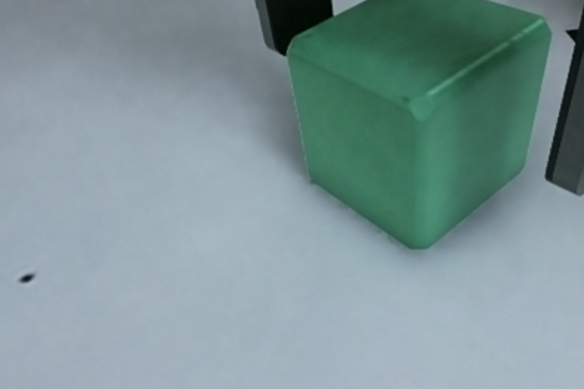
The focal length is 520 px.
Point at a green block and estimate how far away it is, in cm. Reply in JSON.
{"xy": [429, 96], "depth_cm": 10.7}
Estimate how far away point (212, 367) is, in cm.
12.4
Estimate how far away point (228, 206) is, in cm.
16.3
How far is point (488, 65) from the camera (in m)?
0.114
